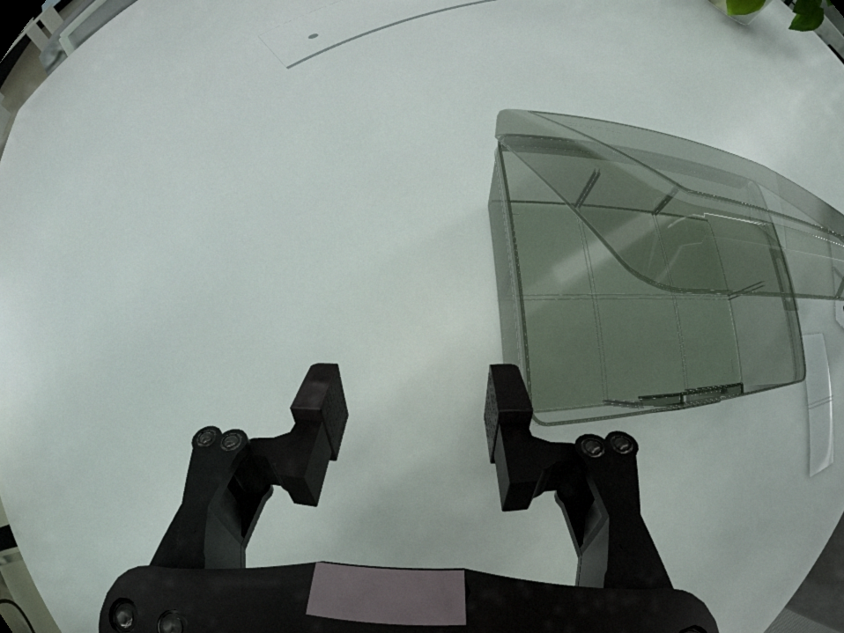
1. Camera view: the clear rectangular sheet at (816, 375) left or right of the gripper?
Right
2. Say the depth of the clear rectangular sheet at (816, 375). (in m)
0.159 m
